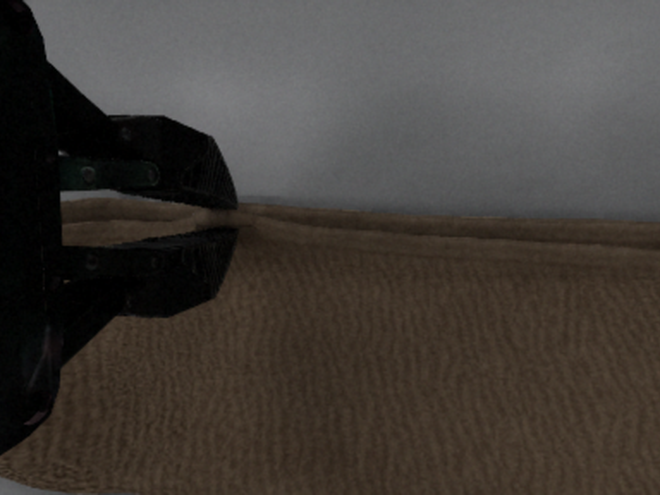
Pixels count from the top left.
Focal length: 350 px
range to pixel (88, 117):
10.2cm
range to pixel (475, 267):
20.2cm
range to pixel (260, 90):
27.3cm
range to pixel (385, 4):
27.6cm
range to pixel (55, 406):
21.1cm
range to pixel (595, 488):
16.4cm
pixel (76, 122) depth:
10.0cm
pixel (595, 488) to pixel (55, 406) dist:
28.9cm
